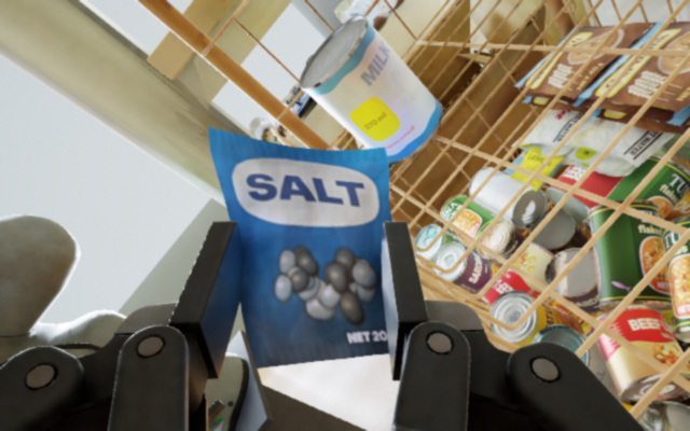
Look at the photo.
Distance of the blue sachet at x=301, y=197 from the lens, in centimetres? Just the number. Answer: 13.3
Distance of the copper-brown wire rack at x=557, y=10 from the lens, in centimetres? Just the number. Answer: 53.7
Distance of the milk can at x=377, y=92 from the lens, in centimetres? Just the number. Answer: 31.8
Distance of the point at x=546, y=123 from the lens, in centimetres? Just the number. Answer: 50.3
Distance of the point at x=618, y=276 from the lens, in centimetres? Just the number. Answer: 34.6
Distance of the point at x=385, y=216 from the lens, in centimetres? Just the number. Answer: 13.7
